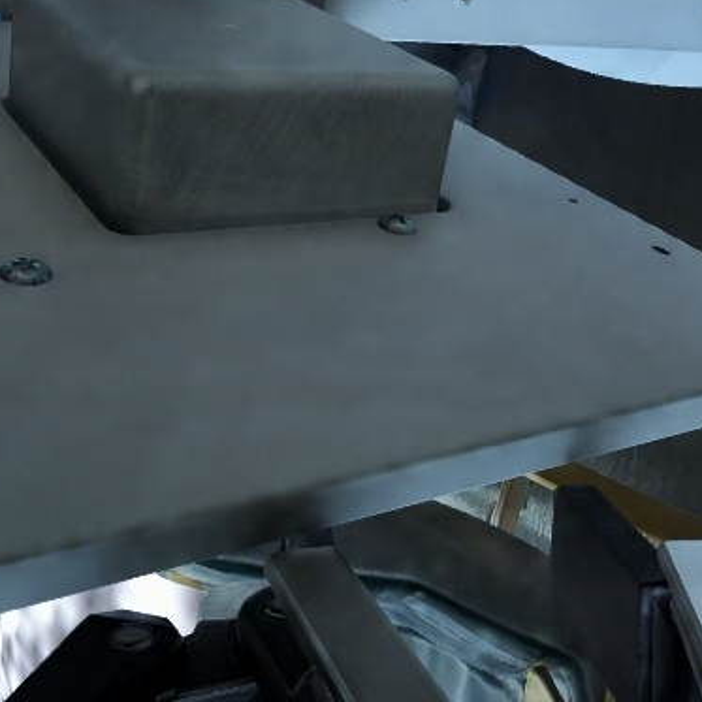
TCP delta to the surface at (377, 315) - 0.8 cm left, 3.1 cm up, 2.3 cm forward
the surface at (10, 6) lateral displacement relative to the gripper - 11.2 cm left
Image vertical correction to aim the jaws at the surface at (10, 6) - up
